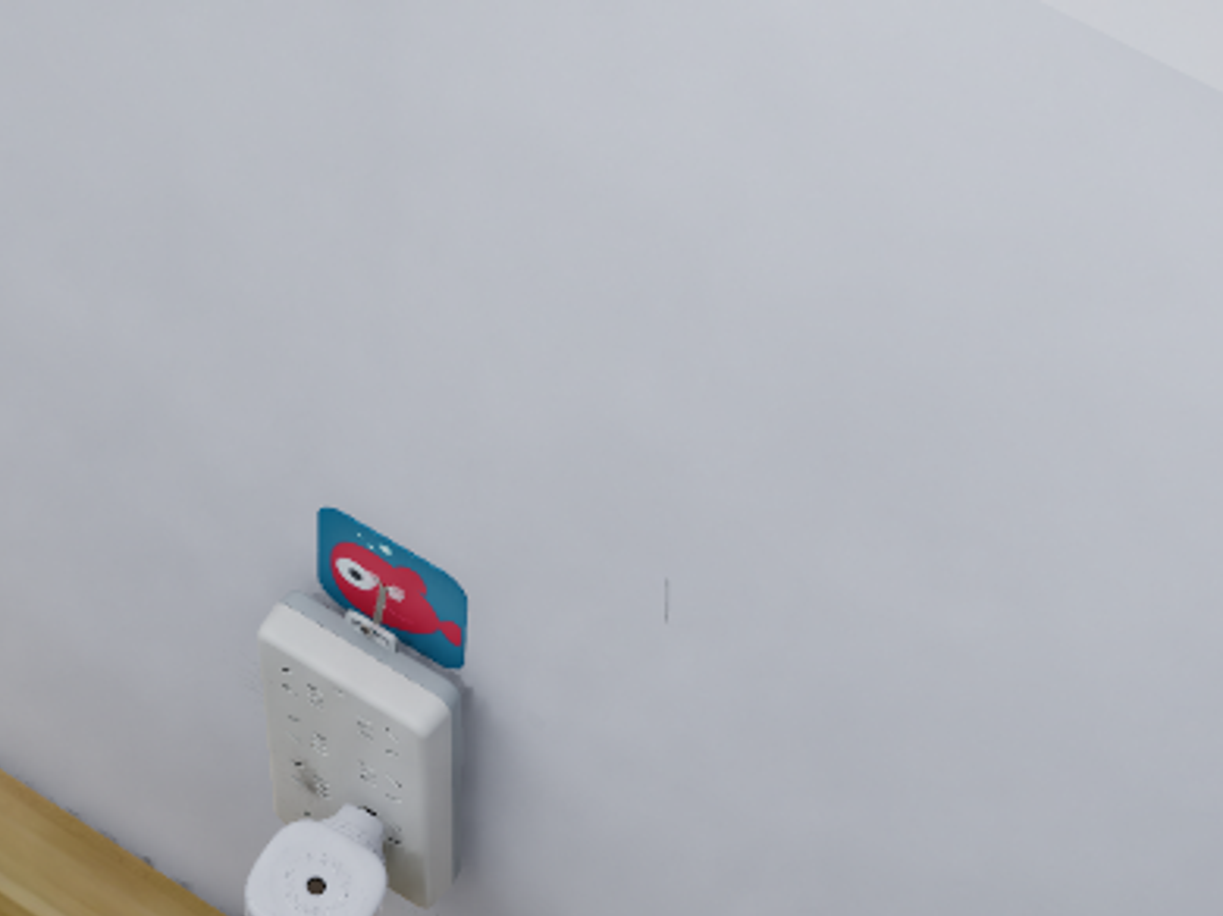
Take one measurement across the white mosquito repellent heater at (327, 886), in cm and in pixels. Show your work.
Actual size ≈ 5.7 cm
Endpoints: (260, 853), (379, 912)
Apparent size = √((379 − 260)² + (912 − 853)²) = 133 px
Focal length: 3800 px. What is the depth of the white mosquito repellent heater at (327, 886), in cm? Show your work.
Distance = focal length × actual size ÷ apparent size = 3800 × 5.7 ÷ 133 = 162.9 cm
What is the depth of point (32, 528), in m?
1.732
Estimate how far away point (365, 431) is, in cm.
147.8
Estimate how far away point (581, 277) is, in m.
1.306
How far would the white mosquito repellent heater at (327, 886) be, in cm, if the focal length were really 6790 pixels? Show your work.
Distance = focal length × actual size ÷ apparent size = 6790 × 5.7 ÷ 133 = 291.0 cm
